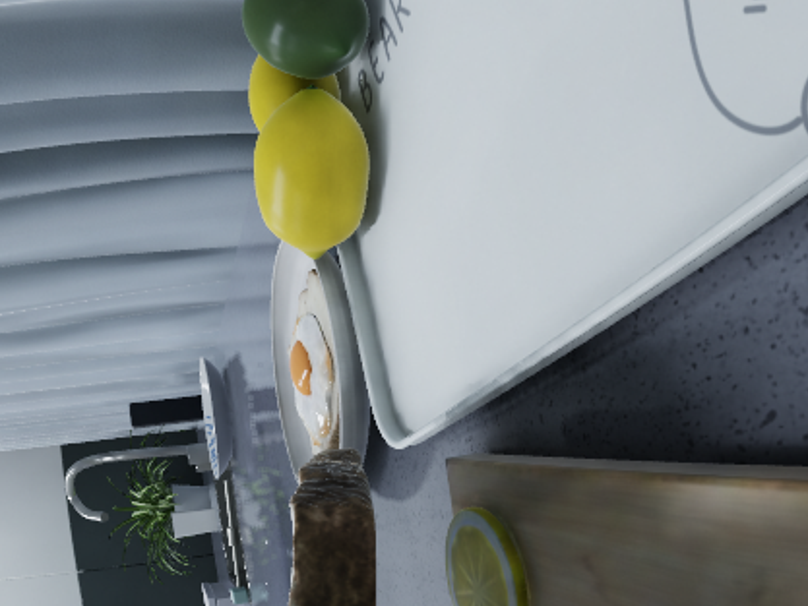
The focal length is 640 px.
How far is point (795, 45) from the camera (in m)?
0.090
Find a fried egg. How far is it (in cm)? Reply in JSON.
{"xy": [309, 378], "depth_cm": 41.7}
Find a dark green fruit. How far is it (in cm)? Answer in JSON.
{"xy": [295, 14], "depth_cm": 27.4}
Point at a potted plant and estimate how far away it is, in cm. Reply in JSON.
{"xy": [161, 508], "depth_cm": 204.4}
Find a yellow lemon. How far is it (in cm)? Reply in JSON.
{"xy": [297, 179], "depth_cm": 30.4}
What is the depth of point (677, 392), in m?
0.149
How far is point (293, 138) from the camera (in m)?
0.298
